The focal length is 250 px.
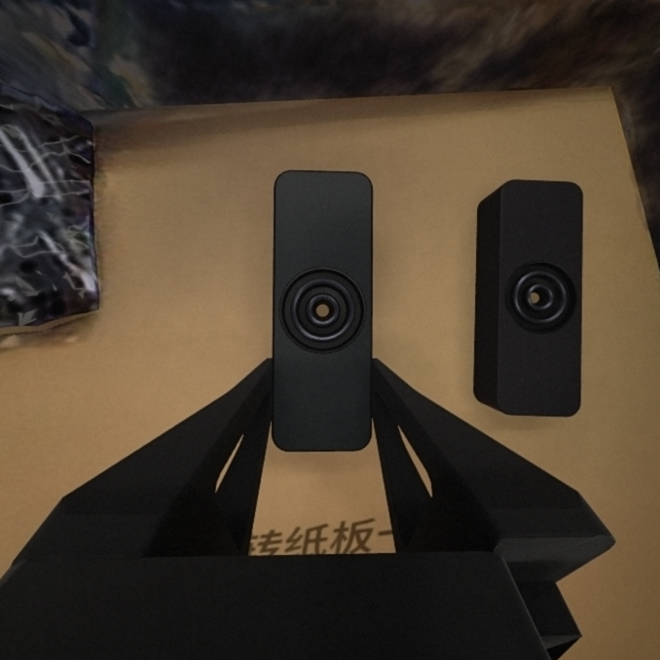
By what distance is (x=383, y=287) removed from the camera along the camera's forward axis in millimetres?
149

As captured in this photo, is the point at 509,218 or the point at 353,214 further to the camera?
the point at 509,218

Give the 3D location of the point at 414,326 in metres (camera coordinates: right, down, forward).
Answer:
(0.050, -0.003, 0.151)

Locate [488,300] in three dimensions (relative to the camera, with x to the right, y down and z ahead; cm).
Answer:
(8.7, -1.8, 13.9)

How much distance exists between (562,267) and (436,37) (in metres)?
0.137

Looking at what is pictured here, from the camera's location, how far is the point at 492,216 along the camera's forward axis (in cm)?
13.6

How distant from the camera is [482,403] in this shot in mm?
150

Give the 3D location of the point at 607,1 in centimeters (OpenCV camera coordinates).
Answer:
(13.6, -16.1, 11.7)

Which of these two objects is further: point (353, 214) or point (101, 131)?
point (101, 131)

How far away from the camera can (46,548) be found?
0.116 feet

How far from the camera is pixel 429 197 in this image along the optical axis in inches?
5.86

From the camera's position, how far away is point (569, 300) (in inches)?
5.28

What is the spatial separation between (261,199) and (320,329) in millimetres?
93

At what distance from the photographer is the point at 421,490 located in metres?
0.089

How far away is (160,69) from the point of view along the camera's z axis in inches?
5.10

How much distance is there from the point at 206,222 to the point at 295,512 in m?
0.179

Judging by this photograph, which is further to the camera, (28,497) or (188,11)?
(28,497)

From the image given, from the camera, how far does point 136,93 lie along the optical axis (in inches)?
5.56

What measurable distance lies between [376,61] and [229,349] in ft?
0.606

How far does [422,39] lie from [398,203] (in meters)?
0.080

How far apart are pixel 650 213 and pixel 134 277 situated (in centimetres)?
32.9
